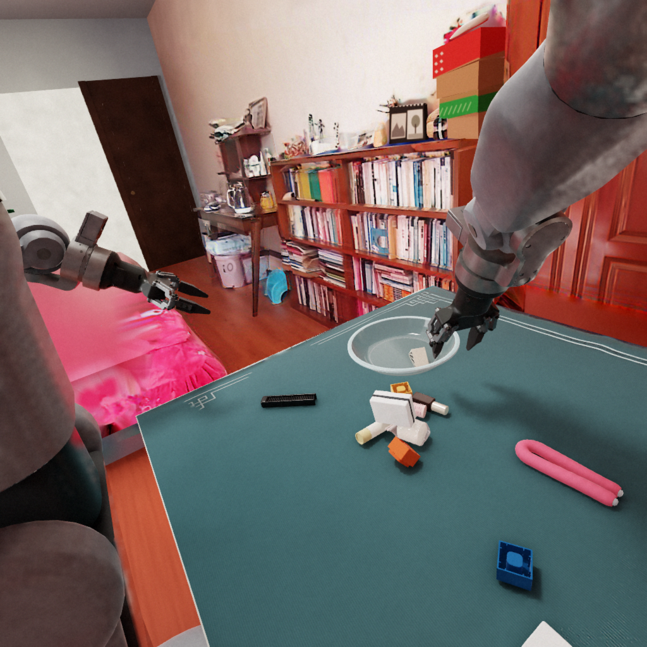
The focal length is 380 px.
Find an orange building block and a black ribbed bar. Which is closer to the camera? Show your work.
Orange building block: pixel (402, 453), depth ≈ 53.0 cm
Black ribbed bar: pixel (304, 397), depth ≈ 71.2 cm
Compare the depths: 53.0 < 71.2
Closer to the camera: orange building block
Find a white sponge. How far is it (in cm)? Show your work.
Pixel: (382, 410)
Edge pixels: (370, 406), (415, 411)
Apparent size = √((415 − 370)² + (411 − 406)²) = 45 px
True size ≈ 6.6 cm
Distance = focal length × true size ÷ apparent size = 380 × 6.6 ÷ 45 = 55.7 cm
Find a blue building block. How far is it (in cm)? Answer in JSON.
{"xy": [515, 557], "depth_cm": 39.1}
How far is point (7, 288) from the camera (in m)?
0.264
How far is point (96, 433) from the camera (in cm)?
46.4
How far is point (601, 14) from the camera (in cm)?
14.8
